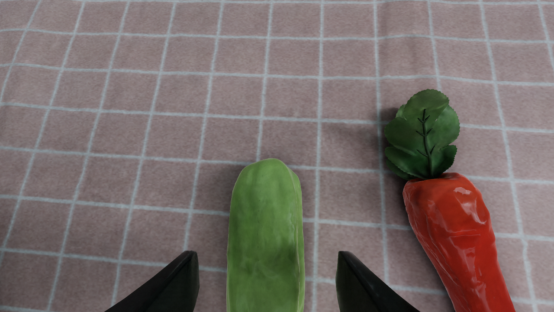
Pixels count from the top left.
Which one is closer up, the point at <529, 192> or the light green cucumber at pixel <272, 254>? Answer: The light green cucumber at pixel <272, 254>
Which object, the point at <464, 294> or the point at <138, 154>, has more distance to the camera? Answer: The point at <138, 154>
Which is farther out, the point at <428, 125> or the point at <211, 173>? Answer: The point at <211, 173>
